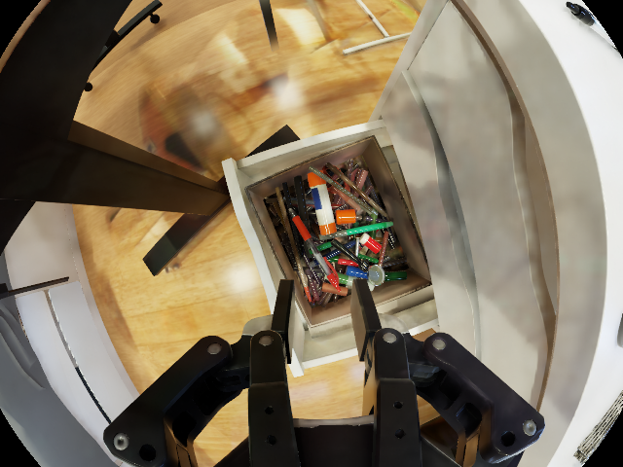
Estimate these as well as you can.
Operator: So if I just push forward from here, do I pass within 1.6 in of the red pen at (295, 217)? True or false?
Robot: false
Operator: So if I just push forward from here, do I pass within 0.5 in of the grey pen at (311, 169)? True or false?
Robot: false
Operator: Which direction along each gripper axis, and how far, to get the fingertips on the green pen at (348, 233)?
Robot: right by 2.0 in; down by 2.7 in; forward by 9.3 in
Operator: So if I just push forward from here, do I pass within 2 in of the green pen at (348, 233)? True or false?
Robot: false
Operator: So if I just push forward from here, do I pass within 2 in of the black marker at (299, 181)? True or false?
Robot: true
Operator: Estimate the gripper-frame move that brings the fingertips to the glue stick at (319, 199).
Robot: right by 0.2 in; down by 0.7 in; forward by 9.3 in
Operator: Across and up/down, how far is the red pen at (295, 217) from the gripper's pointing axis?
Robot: left by 1.2 in; down by 1.7 in
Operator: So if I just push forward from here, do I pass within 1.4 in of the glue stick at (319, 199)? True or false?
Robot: true
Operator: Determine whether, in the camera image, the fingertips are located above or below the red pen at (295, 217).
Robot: below
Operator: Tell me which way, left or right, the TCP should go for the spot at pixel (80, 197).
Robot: left
